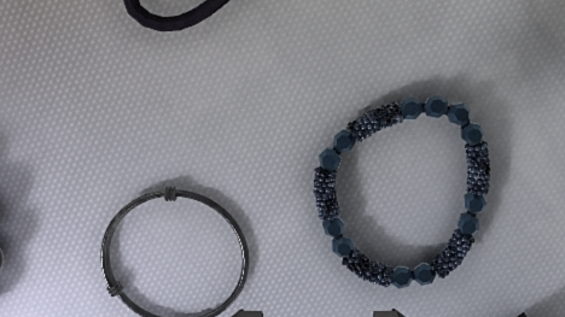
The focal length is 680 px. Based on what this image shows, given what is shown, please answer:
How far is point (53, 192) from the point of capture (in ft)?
0.790

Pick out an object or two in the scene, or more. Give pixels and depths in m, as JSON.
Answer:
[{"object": "black hair tie", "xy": [141, 15], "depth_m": 0.207}, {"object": "dark blue bead bracelet", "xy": [469, 128], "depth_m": 0.217}, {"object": "dark metallic bangle", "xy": [121, 213], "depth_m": 0.237}]

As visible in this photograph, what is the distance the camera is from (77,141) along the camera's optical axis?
9.23 inches

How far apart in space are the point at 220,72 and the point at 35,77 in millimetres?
62

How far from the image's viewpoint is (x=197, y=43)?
221 mm

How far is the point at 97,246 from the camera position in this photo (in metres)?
0.246

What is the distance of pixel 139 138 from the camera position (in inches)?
9.16

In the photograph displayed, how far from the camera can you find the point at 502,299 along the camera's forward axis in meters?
0.243

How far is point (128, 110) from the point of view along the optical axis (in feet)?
0.754

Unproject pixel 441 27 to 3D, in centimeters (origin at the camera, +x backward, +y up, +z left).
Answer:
(-21.4, 4.3, -5.1)

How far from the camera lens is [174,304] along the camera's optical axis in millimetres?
251

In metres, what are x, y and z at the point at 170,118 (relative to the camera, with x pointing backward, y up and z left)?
(-0.230, 0.014, 0.037)
